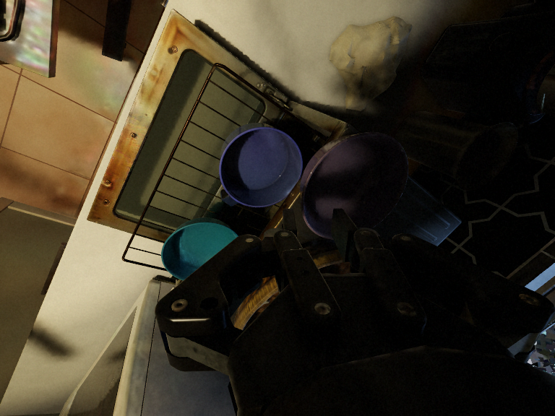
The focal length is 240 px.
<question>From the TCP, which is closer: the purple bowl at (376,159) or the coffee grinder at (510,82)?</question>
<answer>the purple bowl</answer>
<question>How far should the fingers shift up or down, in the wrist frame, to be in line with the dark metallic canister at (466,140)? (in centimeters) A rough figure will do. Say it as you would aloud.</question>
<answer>three centimetres up</answer>
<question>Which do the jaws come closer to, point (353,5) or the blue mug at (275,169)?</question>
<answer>the blue mug at (275,169)</answer>
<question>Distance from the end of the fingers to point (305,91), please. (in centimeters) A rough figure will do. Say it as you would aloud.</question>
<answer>thirty-seven centimetres</answer>
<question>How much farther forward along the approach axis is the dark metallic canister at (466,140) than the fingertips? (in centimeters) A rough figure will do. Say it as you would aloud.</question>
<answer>twenty-eight centimetres</answer>
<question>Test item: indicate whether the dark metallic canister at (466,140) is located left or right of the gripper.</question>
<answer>right</answer>
